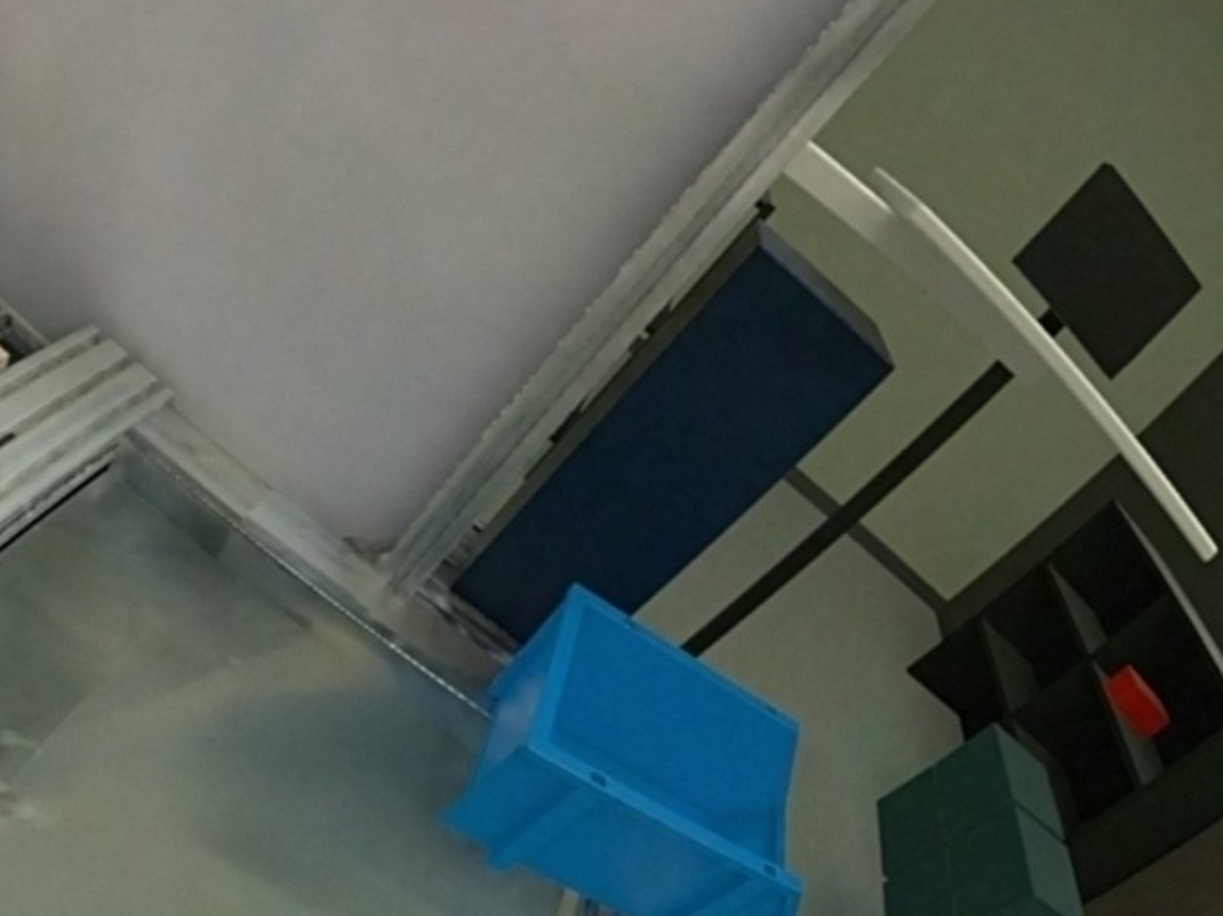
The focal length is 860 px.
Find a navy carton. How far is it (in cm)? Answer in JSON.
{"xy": [798, 369], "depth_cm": 48.6}
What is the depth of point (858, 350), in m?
0.472
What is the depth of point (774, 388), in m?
0.494
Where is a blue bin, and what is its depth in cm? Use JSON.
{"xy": [579, 769], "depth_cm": 42.2}
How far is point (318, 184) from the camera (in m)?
0.484
